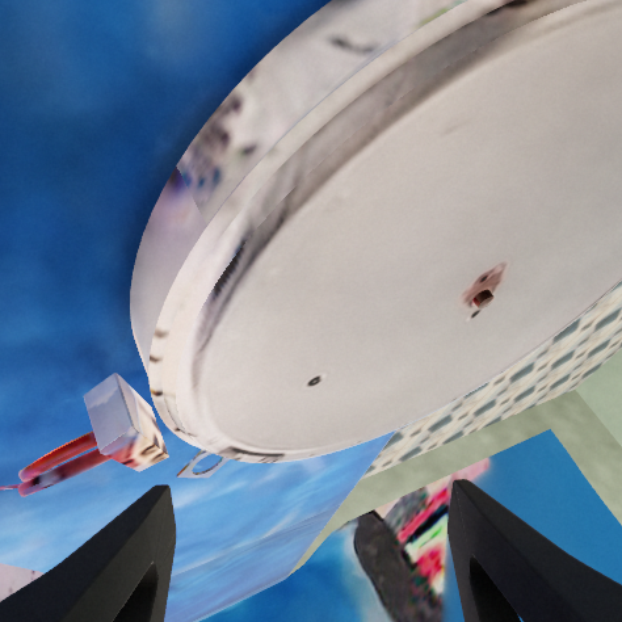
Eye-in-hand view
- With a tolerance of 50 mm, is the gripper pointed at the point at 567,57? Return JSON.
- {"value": false}
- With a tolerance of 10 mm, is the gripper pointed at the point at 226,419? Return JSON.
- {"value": false}
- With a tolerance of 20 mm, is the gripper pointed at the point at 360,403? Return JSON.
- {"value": false}
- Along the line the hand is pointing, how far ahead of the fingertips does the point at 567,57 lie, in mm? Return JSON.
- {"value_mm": 22}
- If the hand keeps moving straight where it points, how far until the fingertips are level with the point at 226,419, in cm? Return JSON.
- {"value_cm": 4.2}
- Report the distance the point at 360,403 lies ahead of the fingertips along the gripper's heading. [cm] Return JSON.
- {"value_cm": 7.6}
